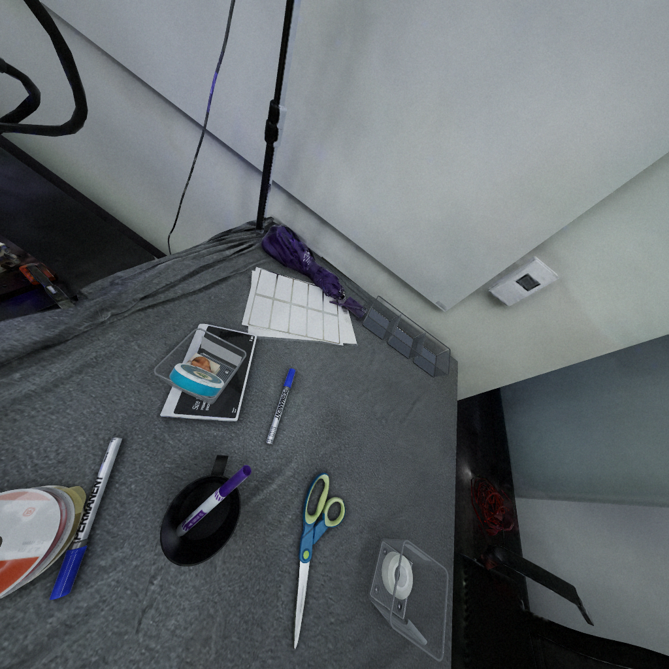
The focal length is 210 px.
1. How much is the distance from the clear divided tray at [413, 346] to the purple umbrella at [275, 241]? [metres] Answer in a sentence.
The vector from the clear divided tray at [413, 346] to the purple umbrella at [275, 241] has a length of 0.57 metres.
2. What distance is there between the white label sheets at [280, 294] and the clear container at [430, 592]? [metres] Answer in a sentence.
The vector from the white label sheets at [280, 294] to the clear container at [430, 592] has a length of 0.69 metres.
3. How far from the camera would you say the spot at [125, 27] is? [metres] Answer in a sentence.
The distance from the camera to the spot at [125, 27] is 0.57 metres.
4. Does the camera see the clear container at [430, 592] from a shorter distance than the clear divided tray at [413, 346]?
Yep.
